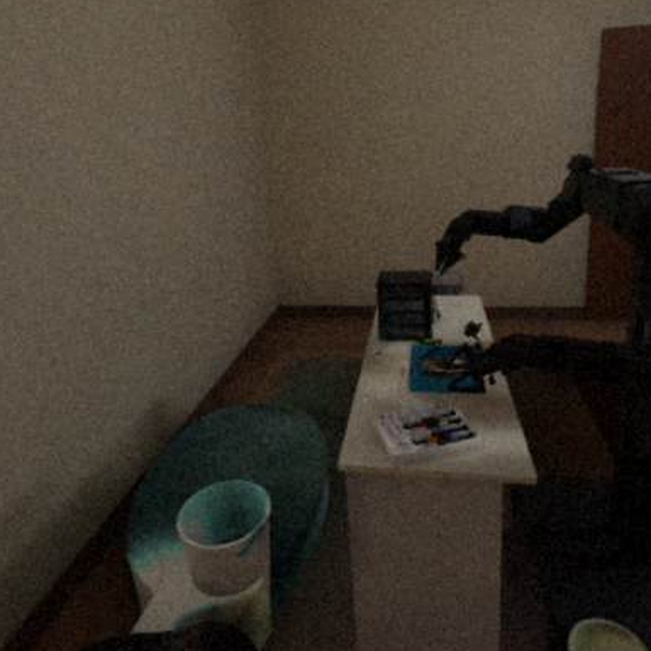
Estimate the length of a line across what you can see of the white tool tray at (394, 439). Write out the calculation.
Physical size ≈ 23.7 cm
Edges: (381, 440), (467, 421)
Size in pixels = sqrt((467 - 381)^2 + (440 - 421)^2) = 88 px
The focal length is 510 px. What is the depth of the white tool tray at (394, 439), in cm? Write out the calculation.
Distance = focal length * physical size / size in pixels = 510 * 23.7 / 88 = 137.4 cm
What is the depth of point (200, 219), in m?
2.813
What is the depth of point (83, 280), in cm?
186.5
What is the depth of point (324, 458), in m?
2.105
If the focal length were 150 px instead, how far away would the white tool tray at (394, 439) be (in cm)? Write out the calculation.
Distance = focal length * physical size / size in pixels = 150 * 23.7 / 88 = 40.4 cm
